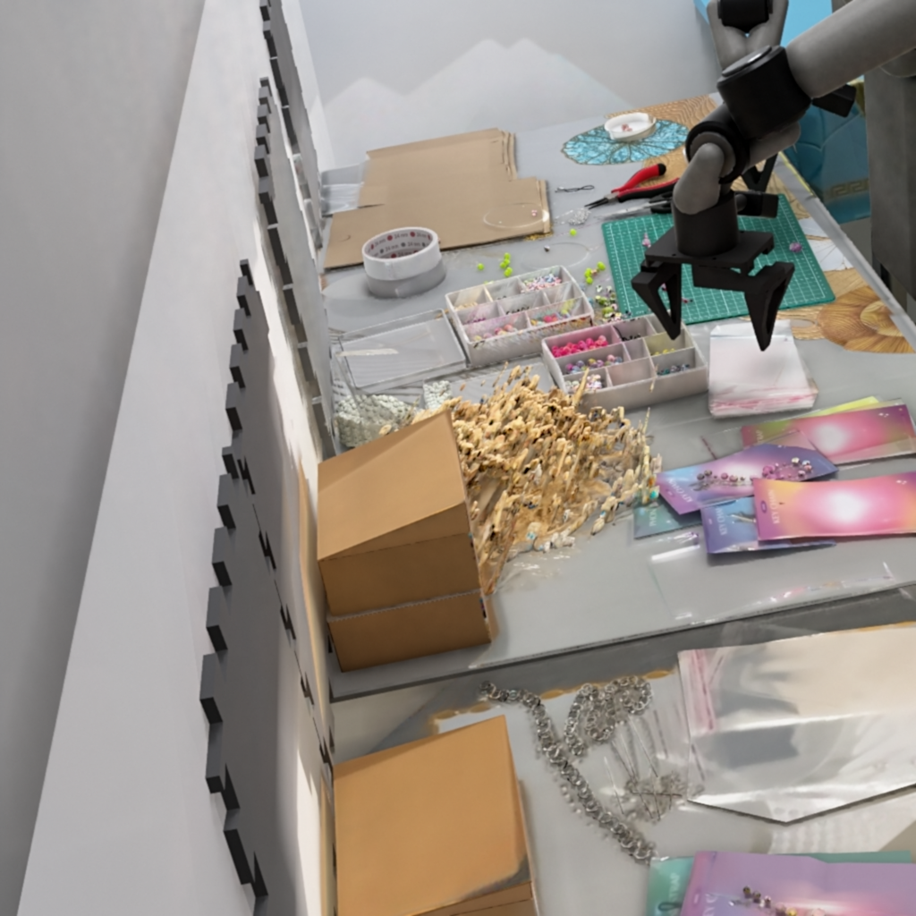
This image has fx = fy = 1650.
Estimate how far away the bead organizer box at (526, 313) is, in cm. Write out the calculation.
True span ≈ 14.4 cm
Opposite edges: (457, 331), (586, 298)
Span in the image = √((586 - 457)² + (331 - 298)²) = 133 px
Distance = focal length · true span / span in the image = 1650 · 14.4 / 133 = 178.6 cm
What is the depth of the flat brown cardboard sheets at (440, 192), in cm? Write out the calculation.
True span ≈ 23.7 cm
Opposite edges: (357, 207), (536, 177)
Span in the image = √((536 - 357)² + (207 - 177)²) = 181 px
Distance = focal length · true span / span in the image = 1650 · 23.7 / 181 = 216.0 cm
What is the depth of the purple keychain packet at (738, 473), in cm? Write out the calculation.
True span ≈ 15.0 cm
Opposite edges: (661, 495), (820, 452)
Span in the image = √((820 - 661)² + (495 - 452)²) = 165 px
Distance = focal length · true span / span in the image = 1650 · 15.0 / 165 = 150.0 cm
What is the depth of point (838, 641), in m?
1.23
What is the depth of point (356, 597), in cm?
127.6
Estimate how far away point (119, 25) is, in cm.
110.1
